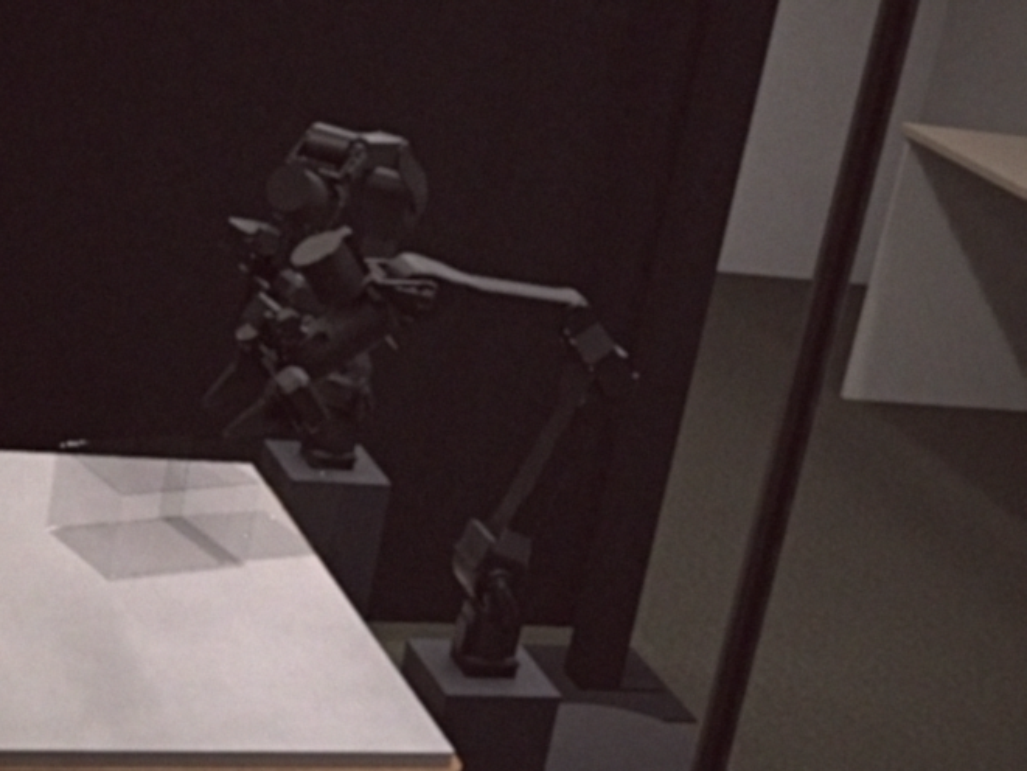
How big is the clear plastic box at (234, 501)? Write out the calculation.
Real size ≈ 35.6 cm
Edges: (46, 515), (341, 494)
Apparent size = √((341 − 46)² + (515 − 494)²) = 296 px
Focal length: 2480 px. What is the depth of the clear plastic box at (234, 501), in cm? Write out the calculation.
Depth = focal length × real size ÷ apparent size = 2480 × 35.6 ÷ 296 = 298.3 cm
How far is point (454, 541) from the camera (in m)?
4.488
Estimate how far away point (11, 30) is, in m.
3.871
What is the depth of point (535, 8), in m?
4.149
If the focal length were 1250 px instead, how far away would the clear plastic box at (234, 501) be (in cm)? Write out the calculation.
Depth = focal length × real size ÷ apparent size = 1250 × 35.6 ÷ 296 = 150.3 cm
